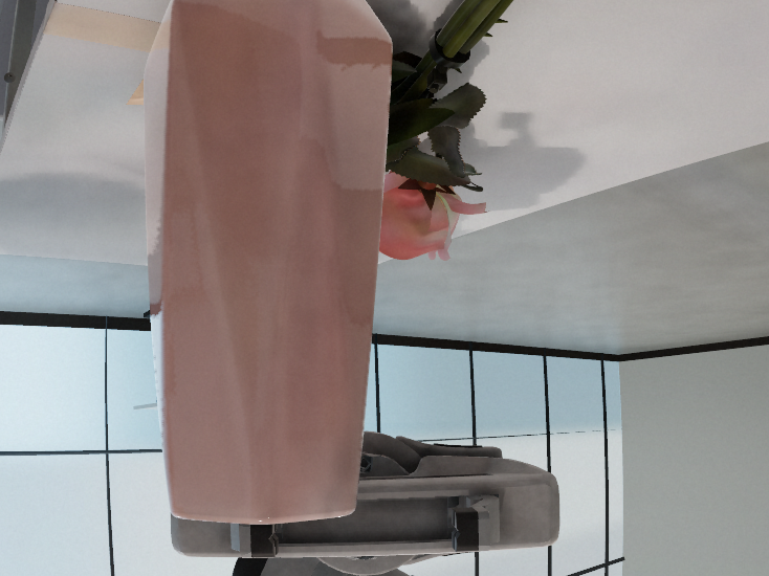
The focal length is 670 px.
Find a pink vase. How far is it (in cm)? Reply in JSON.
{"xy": [291, 302], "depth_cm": 18.9}
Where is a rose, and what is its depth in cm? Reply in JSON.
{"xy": [413, 200], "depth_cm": 37.8}
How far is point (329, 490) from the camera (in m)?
0.20
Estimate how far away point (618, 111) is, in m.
0.33
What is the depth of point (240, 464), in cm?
19.0
